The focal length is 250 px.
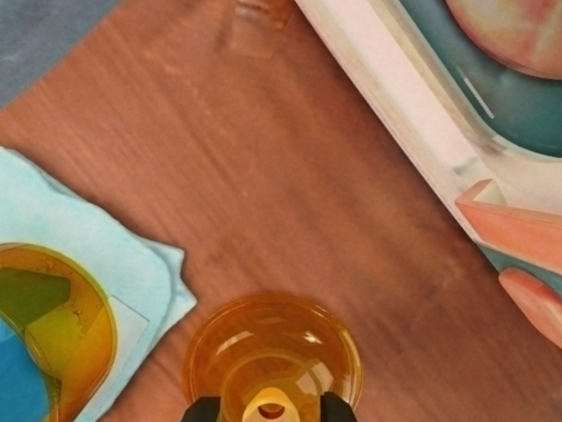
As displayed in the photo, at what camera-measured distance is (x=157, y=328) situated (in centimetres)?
11.7

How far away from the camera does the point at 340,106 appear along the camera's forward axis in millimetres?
110

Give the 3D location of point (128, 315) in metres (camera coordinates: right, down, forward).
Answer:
(-0.069, 0.047, 0.115)

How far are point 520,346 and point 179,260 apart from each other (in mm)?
170

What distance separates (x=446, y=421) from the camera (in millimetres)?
135

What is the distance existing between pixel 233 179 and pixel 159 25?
0.231 ft

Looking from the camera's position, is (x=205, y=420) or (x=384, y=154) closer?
(x=205, y=420)

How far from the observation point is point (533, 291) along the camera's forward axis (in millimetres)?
88

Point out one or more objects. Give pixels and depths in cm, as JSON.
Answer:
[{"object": "light blue cloth", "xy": [108, 249], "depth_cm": 11.1}, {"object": "orange pot", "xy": [64, 308], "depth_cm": 9.3}]

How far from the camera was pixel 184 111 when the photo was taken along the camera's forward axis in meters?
0.110

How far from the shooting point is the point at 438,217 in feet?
0.388

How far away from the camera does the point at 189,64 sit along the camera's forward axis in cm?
10.7

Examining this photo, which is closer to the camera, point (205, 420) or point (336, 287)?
point (205, 420)

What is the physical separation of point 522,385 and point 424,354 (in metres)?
0.053

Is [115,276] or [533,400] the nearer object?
[115,276]

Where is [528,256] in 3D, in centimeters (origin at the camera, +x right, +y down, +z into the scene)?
(6.3, 1.1, 6.6)

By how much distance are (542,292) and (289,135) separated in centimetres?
10.6

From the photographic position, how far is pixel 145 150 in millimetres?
112
